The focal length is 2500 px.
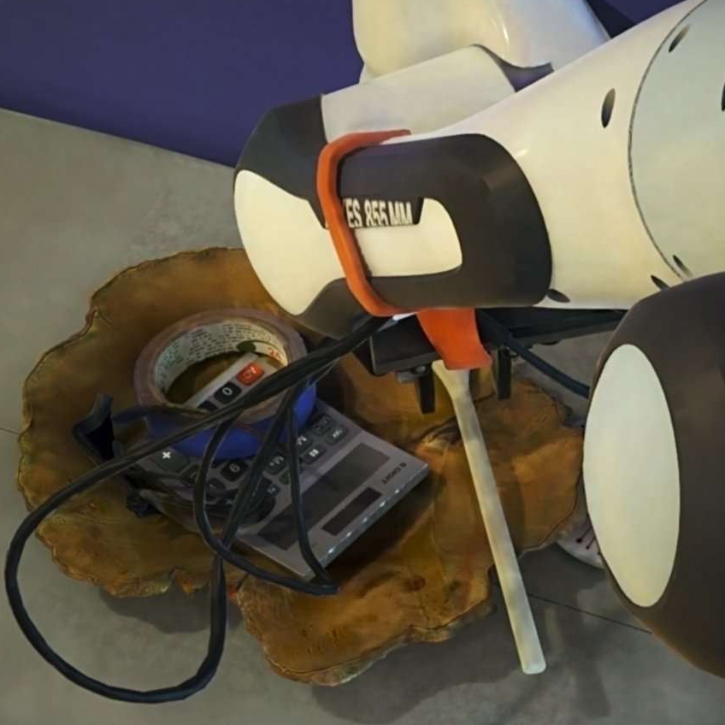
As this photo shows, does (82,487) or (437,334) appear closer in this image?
(82,487)

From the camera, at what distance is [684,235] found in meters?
0.750

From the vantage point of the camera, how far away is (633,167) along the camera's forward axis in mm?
770

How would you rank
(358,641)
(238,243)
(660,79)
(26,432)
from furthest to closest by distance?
(238,243) → (26,432) → (358,641) → (660,79)

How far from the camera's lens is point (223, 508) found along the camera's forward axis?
128.5 cm

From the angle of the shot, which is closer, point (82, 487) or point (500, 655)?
point (82, 487)

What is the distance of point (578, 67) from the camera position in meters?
0.819

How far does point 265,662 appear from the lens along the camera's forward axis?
4.354 feet

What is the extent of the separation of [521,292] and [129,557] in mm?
533

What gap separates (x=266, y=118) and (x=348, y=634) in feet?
1.229

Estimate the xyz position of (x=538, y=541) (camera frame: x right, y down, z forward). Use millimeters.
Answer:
(91, 93, 1299)

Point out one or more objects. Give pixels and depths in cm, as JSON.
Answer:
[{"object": "black glasses", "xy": [97, 434], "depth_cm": 136.9}, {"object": "wooden spoon", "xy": [476, 465], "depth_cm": 131.9}, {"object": "blue tape roll", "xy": [173, 344], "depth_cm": 139.7}]

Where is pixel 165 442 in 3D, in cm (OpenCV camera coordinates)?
(-8.0, 3.2, 101.5)

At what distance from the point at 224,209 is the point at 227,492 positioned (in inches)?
10.45

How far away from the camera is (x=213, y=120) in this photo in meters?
1.509

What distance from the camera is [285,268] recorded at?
98.6cm

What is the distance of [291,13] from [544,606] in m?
0.360

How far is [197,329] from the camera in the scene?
1.402m
